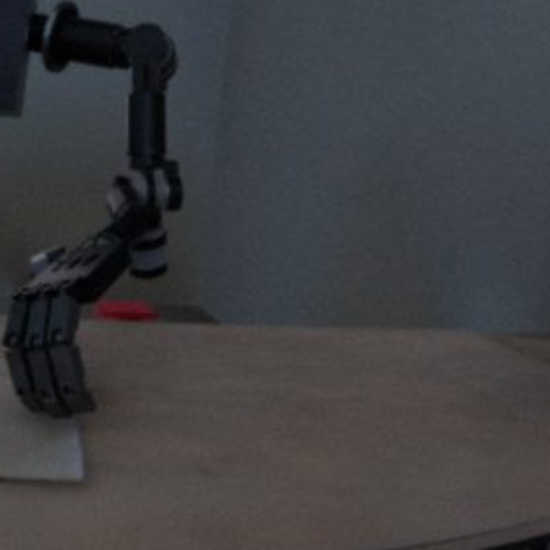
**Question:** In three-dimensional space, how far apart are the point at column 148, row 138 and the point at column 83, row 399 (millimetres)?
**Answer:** 673 mm

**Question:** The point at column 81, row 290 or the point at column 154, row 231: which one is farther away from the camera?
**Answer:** the point at column 154, row 231

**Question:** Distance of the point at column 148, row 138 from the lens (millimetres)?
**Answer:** 1220 mm

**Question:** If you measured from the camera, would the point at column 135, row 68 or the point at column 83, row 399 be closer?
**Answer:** the point at column 83, row 399

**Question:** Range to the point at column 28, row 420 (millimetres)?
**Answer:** 702 mm

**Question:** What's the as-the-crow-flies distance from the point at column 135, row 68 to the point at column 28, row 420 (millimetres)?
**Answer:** 808 mm

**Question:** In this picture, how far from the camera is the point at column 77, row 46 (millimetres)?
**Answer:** 1266 mm

